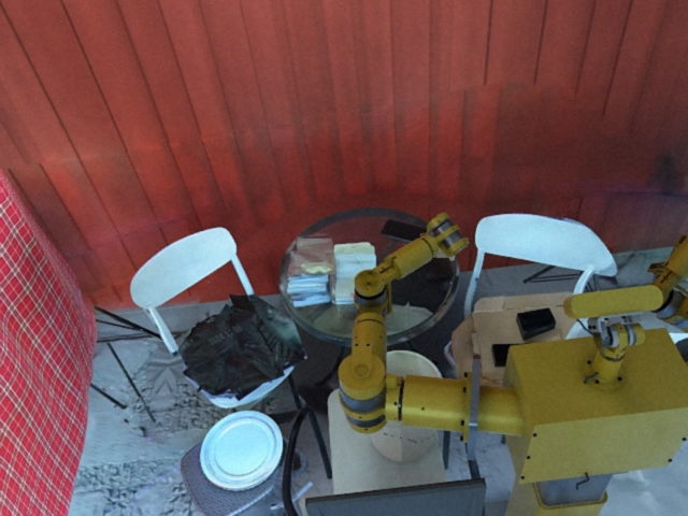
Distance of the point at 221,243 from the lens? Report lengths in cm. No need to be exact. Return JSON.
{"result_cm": 216}
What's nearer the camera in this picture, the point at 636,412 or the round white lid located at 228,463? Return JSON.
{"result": "point at 636,412"}
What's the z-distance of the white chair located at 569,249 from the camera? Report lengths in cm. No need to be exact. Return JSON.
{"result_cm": 202}
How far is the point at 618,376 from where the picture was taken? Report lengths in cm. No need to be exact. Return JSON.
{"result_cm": 112}
